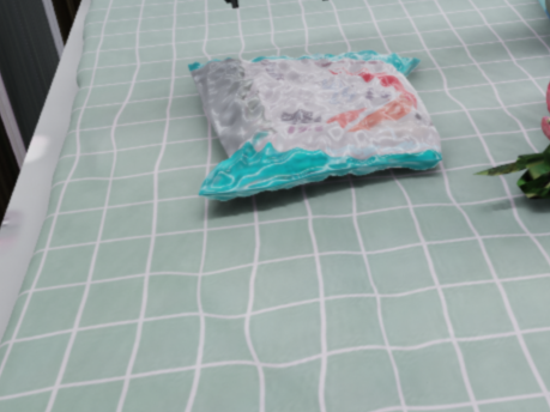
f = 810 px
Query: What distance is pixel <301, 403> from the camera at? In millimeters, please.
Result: 466
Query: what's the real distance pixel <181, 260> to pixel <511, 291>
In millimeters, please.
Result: 232
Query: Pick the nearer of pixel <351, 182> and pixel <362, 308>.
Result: pixel <362, 308>
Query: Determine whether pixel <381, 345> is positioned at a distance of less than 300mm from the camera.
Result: no
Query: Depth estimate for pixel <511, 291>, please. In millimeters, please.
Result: 529
